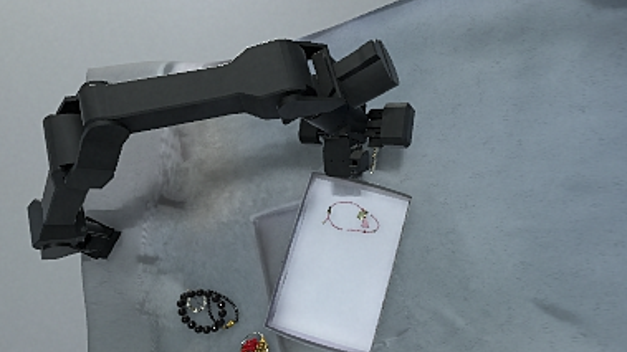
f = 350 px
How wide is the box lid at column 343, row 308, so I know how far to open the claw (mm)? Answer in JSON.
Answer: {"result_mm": 205}
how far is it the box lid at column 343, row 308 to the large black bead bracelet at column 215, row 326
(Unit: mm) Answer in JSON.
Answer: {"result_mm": 239}
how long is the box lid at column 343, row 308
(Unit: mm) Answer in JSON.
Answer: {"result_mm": 324}
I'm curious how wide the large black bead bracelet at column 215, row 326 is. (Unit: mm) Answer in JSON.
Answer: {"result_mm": 93}
